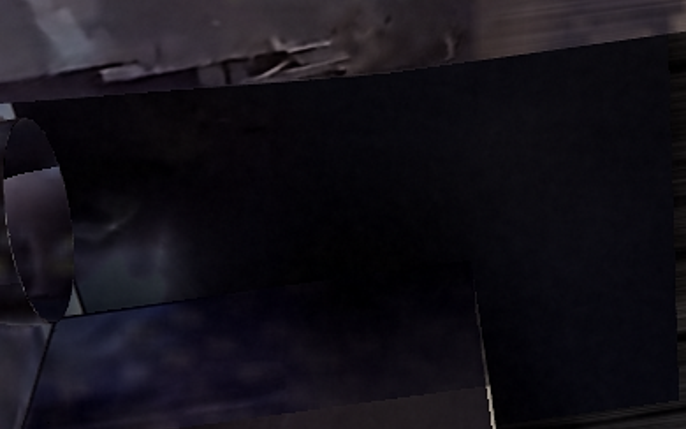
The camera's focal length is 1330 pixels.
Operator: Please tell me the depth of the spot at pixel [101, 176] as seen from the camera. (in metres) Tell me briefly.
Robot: Roughly 1.78 m.
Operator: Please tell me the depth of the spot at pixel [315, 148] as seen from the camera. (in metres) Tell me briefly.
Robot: Roughly 1.76 m.
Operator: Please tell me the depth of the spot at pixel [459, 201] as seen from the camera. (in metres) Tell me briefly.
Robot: Roughly 1.81 m.
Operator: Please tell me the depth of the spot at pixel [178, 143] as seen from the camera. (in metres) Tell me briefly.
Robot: Roughly 1.76 m.
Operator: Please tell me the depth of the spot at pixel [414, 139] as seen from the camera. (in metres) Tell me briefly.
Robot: Roughly 1.76 m.
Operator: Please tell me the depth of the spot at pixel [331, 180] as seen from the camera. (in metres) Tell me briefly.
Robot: Roughly 1.79 m.
